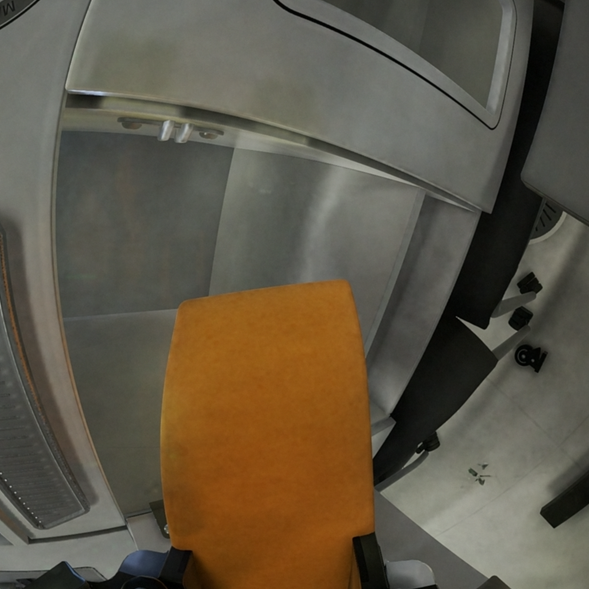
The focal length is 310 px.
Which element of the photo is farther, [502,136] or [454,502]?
[454,502]

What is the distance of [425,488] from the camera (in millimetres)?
798

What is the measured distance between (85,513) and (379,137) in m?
0.25

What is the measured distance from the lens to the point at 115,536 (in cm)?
14.6

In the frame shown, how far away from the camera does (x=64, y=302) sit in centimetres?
32.3

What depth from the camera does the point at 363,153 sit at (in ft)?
0.41

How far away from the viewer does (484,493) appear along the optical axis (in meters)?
0.63

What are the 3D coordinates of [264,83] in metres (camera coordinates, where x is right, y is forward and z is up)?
(-0.010, 0.085, 0.069)

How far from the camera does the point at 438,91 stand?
0.13 m

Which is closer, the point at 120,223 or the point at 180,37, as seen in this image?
the point at 180,37

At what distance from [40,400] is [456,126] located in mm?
250

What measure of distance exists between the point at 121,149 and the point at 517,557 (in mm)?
1289

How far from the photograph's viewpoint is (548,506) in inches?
16.59

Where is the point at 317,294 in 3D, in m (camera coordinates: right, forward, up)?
(0.006, 0.087, 0.000)

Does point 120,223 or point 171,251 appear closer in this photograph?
point 120,223

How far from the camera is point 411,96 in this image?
0.12 meters

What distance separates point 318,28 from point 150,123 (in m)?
0.07

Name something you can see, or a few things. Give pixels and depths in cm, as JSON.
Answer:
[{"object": "caster", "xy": [527, 352], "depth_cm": 55.8}, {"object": "orange sponge", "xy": [261, 482], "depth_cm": 6.4}]
